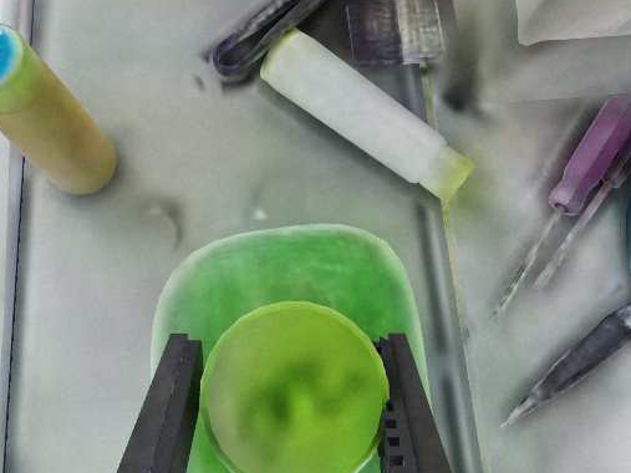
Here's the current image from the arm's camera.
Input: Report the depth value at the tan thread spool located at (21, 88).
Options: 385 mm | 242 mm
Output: 242 mm
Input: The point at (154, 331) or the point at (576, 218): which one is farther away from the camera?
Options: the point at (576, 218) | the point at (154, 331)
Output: the point at (576, 218)
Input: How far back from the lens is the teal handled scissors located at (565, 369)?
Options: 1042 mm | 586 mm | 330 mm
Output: 330 mm
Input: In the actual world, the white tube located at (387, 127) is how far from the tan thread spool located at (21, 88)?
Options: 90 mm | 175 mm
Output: 175 mm
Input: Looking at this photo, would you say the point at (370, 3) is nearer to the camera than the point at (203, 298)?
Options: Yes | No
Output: No
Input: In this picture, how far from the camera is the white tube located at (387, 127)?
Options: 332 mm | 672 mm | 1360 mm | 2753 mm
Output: 332 mm
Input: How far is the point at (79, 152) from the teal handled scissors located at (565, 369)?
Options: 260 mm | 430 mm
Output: 260 mm
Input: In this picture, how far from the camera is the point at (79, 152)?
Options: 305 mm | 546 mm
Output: 305 mm
